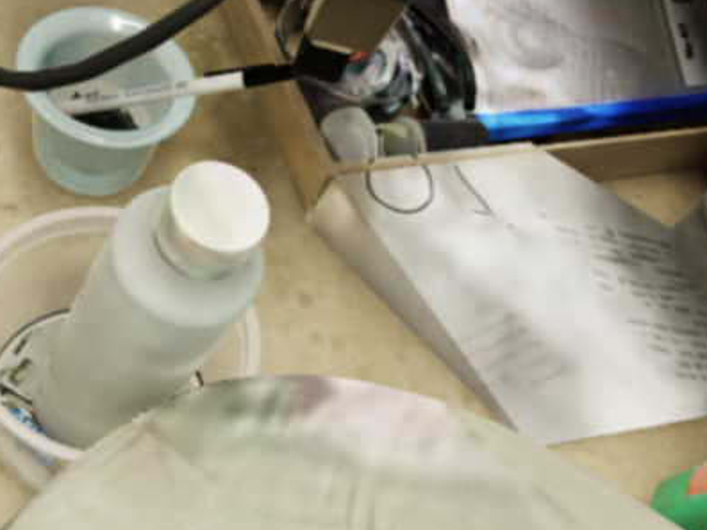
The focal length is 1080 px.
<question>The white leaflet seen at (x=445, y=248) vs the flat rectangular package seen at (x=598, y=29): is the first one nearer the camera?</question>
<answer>yes</answer>
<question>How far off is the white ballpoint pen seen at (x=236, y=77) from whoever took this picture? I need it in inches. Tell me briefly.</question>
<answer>Roughly 19.4 inches from the viewpoint.</answer>
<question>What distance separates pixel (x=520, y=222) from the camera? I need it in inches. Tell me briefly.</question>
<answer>Roughly 22.8 inches from the viewpoint.</answer>
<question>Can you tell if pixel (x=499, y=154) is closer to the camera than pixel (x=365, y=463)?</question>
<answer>no</answer>
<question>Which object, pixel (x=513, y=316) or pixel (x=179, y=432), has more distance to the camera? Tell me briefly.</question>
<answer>Probably pixel (x=513, y=316).</answer>
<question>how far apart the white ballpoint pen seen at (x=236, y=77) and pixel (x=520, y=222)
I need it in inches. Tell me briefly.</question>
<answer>Roughly 6.9 inches.</answer>
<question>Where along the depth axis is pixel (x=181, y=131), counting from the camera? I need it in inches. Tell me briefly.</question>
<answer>Approximately 22.6 inches.</answer>
